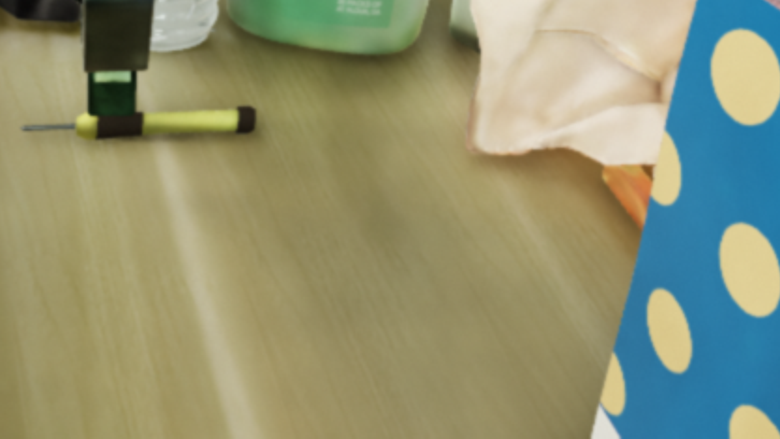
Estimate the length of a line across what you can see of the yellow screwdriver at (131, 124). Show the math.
Real size ≈ 11.5 cm
Edge pixels: (20, 128), (256, 120)
Size in pixels = √((256 - 20)² + (128 - 120)²) = 236 px
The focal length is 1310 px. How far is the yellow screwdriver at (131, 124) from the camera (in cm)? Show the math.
Depth = focal length · real size / size in pixels = 1310 · 11.5 / 236 = 63.8 cm
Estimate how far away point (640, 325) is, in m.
0.45
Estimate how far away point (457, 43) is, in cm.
74.7
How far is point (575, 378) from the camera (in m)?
0.55
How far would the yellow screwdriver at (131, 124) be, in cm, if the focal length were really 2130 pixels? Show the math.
Depth = focal length · real size / size in pixels = 2130 · 11.5 / 236 = 103.8 cm
